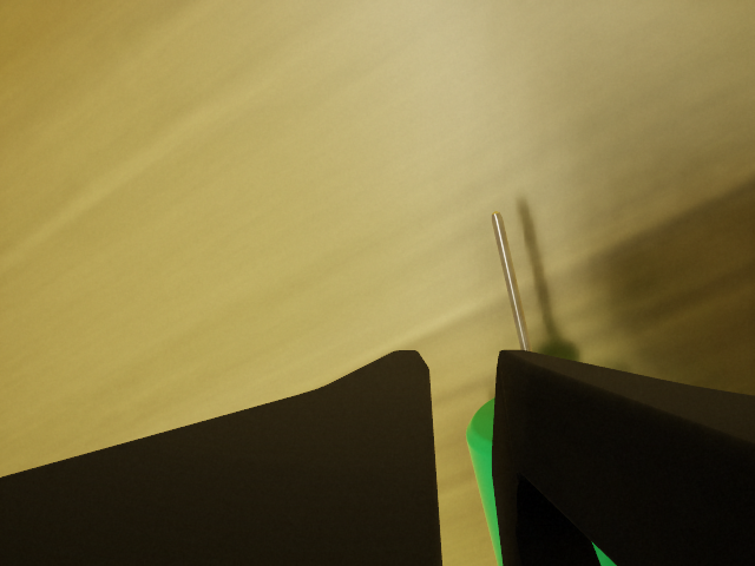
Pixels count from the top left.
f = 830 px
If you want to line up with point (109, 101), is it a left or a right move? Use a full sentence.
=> With respect to the fingers, point (109, 101) is located on the left.
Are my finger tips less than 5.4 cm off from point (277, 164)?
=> no
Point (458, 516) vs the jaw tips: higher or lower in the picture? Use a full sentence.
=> In the picture, point (458, 516) appears lower than the jaw tips.
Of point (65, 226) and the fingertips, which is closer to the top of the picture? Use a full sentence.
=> Point (65, 226) is nearer the top of the picture than the fingertips.
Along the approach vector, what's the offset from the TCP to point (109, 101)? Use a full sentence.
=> Counting only the direction the gripper points, point (109, 101) is ahead of the jaw tips by 10.4 cm.
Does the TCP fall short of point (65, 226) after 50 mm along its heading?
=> yes
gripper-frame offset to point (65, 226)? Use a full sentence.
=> Using the gripper's own axes, the move from the fingertips to point (65, 226) is 8.0 cm left, 1.3 cm down and 10.7 cm forward.
